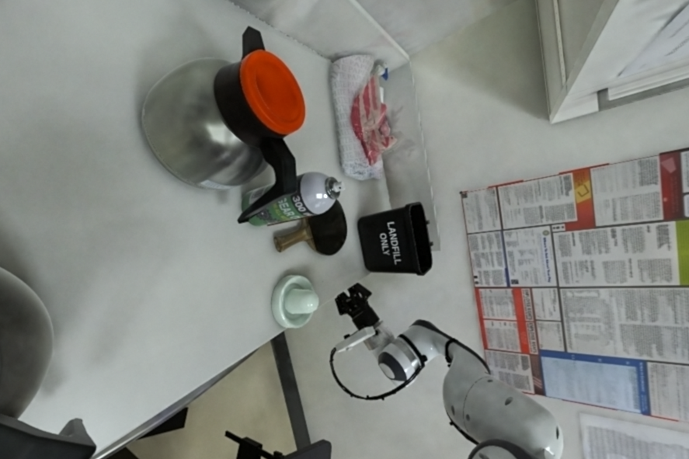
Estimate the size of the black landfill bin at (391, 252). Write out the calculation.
Real size ≈ 19.9 cm
Edges: (361, 249), (429, 236)
Size in the image = √((429 − 361)² + (249 − 236)²) = 69 px
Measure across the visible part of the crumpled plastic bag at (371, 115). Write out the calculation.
Real size ≈ 19.9 cm
Edges: (361, 91), (388, 155)
Size in the image = √((388 − 361)² + (155 − 91)²) = 69 px
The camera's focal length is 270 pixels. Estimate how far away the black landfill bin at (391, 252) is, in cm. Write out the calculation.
Distance from the camera = focal length × real size / size in the image = 270 × 19.9 / 69 = 77.9 cm
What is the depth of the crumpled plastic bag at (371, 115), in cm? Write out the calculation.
Distance from the camera = focal length × real size / size in the image = 270 × 19.9 / 69 = 77.9 cm
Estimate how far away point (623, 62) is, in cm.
33.9
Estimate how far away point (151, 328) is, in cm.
34.5
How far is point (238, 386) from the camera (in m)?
1.36
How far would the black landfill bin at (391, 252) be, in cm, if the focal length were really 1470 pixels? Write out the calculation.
Distance from the camera = focal length × real size / size in the image = 1470 × 19.9 / 69 = 424.0 cm
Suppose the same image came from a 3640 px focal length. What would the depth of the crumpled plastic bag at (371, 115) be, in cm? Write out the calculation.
Distance from the camera = focal length × real size / size in the image = 3640 × 19.9 / 69 = 1049.8 cm
